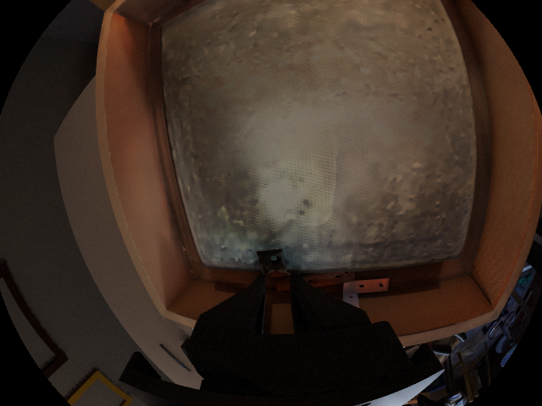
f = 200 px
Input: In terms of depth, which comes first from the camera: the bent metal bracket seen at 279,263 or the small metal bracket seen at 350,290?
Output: The bent metal bracket
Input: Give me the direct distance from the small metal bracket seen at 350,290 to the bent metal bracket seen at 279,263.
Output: 0.072 m
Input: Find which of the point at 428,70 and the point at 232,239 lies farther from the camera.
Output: The point at 232,239
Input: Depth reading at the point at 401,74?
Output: 0.069 m
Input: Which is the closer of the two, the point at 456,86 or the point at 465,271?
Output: The point at 456,86
